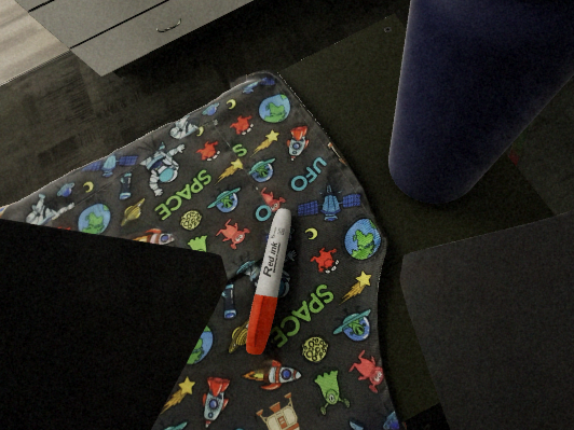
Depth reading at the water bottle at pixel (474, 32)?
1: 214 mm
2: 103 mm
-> 2
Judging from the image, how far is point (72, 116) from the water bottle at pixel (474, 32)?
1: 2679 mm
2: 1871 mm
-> 2
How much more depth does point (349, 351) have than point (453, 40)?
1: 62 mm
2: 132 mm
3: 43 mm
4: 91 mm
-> 2
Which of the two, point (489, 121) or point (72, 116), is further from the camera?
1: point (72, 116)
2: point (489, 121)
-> 1
